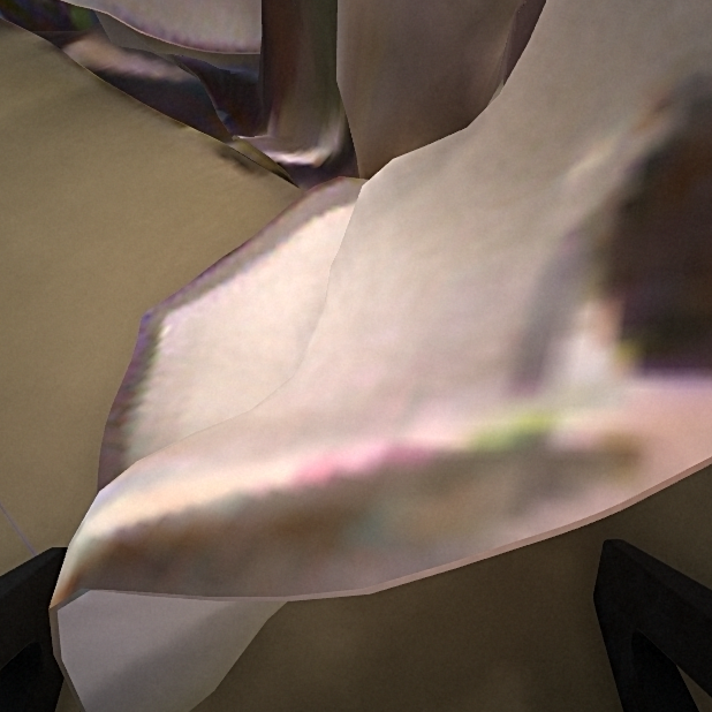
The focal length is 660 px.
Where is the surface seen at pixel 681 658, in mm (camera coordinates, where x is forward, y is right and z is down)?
(86, 43, 40)

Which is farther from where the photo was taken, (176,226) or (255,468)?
(176,226)

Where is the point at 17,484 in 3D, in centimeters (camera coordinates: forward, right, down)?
(12.9, -6.7, 2.5)

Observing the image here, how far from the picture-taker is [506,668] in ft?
0.35

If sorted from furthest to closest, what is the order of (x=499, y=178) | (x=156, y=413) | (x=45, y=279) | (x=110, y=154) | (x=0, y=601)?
(x=110, y=154)
(x=45, y=279)
(x=156, y=413)
(x=0, y=601)
(x=499, y=178)

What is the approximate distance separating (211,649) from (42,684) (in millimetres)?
42

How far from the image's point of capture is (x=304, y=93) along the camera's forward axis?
0.21 meters

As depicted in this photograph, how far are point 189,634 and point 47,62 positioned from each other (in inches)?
9.60

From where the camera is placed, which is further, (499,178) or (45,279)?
(45,279)

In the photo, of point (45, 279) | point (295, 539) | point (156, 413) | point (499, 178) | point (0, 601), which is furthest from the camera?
point (45, 279)

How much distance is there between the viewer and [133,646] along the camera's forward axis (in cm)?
5.9

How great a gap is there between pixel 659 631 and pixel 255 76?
0.23 m

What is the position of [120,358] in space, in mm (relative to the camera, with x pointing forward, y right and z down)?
(150, -54, 1)

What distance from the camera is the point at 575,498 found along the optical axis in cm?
3.3

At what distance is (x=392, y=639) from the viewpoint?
0.11m

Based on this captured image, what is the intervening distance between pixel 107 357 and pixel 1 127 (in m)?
0.11

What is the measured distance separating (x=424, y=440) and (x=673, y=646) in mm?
69

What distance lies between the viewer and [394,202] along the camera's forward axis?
0.230ft

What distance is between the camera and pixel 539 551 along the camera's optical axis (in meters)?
0.12

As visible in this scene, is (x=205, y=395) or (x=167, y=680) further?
(x=205, y=395)

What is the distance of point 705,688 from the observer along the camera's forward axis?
0.08 metres

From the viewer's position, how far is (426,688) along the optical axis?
0.11 m

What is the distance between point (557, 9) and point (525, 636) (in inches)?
3.72
